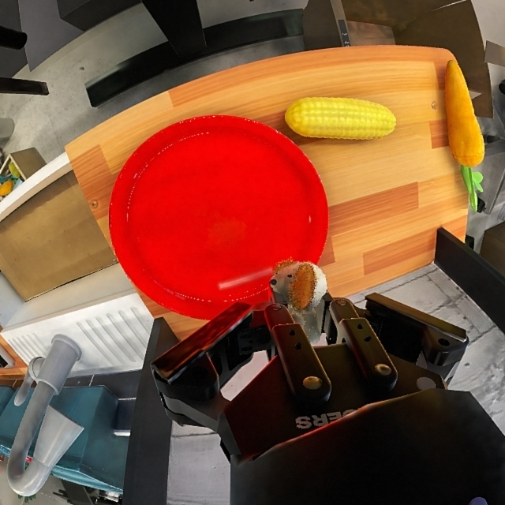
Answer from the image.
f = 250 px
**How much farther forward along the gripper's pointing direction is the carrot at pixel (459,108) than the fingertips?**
22 millimeters

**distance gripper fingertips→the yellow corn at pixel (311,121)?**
118 millimeters

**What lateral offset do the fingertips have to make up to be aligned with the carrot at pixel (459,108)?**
Right by 164 millimeters

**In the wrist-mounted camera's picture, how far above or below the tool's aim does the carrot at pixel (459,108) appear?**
Up by 160 millimeters

